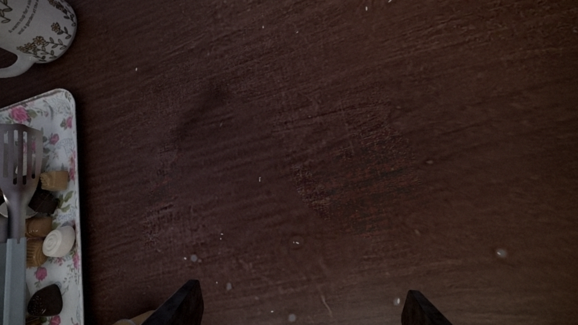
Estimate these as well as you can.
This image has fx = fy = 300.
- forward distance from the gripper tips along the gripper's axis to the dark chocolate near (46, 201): 189mm
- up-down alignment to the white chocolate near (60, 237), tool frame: 134mm down
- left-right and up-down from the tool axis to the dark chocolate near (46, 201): 280mm left; 110mm down
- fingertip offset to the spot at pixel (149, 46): 186mm left; 35mm up; 303mm forward
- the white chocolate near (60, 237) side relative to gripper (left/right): Left
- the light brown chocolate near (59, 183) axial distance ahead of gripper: 205mm
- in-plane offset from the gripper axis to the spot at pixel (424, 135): 103mm right; 20mm down
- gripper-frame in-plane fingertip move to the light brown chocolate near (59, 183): 271mm left; 97mm down
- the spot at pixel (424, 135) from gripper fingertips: 211mm
